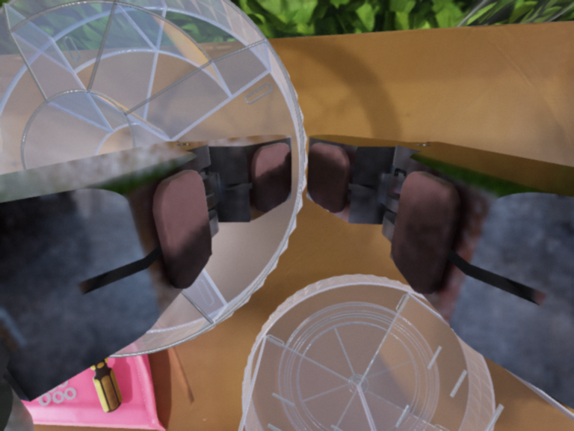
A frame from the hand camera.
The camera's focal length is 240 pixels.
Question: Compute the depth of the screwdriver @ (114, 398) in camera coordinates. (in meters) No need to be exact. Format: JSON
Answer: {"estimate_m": 0.25}

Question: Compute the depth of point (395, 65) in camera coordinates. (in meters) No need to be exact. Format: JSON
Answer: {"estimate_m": 0.25}

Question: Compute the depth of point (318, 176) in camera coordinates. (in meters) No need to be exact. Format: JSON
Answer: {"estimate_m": 0.12}

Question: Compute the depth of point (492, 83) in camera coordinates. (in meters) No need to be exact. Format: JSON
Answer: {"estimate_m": 0.25}

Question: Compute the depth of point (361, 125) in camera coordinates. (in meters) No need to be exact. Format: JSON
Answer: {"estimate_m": 0.25}

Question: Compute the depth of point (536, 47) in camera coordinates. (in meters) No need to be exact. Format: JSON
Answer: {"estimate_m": 0.24}

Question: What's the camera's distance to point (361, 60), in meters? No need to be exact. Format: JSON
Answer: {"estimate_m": 0.25}

